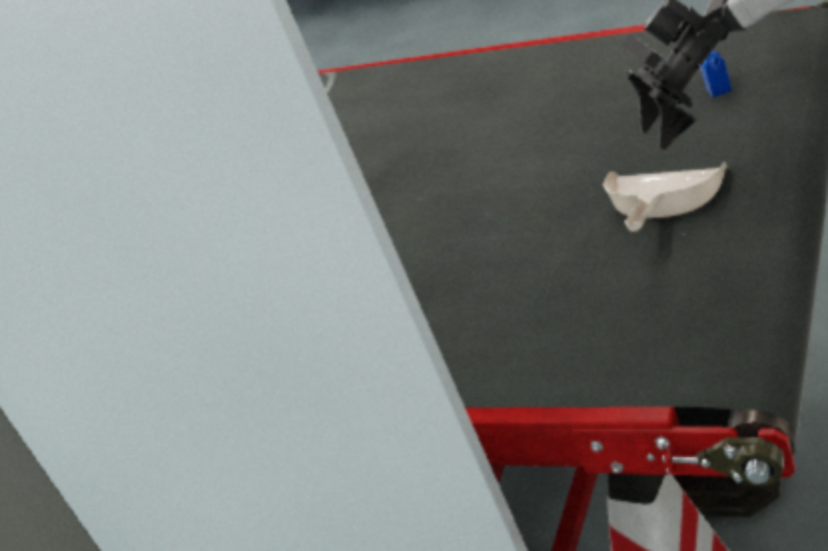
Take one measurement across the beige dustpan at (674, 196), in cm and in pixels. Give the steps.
Real span ~ 19.5 cm
Endpoints: (612, 202), (716, 193)
Apparent span = sqrt((716 - 612)**2 + (202 - 193)**2) = 104 px
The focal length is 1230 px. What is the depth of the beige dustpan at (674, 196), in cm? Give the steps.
Distance from the camera = focal length * real span / apparent span = 1230 * 19.5 / 104 = 230.6 cm
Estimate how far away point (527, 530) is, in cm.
285.2
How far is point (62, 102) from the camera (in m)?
1.762
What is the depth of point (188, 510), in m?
2.297
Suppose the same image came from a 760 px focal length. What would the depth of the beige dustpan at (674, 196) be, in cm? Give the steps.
Distance from the camera = focal length * real span / apparent span = 760 * 19.5 / 104 = 142.5 cm
